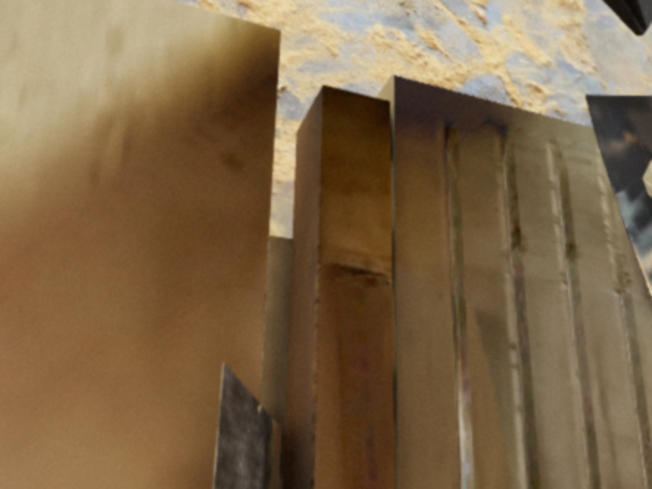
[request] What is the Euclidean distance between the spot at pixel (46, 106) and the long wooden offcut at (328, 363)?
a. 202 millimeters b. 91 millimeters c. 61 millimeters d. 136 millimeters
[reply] d.
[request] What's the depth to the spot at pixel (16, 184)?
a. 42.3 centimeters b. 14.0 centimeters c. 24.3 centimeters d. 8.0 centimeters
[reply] c.
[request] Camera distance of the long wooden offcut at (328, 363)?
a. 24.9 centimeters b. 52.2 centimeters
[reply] a.
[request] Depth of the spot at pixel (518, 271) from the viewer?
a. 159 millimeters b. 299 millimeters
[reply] b.
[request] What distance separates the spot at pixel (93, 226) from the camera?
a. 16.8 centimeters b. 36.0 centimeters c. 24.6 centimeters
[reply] c.
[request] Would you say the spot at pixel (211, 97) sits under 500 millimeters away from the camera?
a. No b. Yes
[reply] b.
